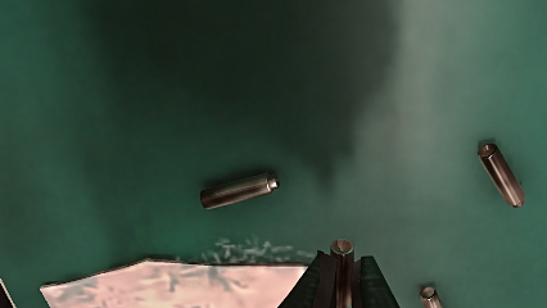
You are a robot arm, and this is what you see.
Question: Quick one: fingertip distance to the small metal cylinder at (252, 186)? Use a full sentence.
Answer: The gap from the gripper tips to the small metal cylinder at (252, 186) is around 35 mm.

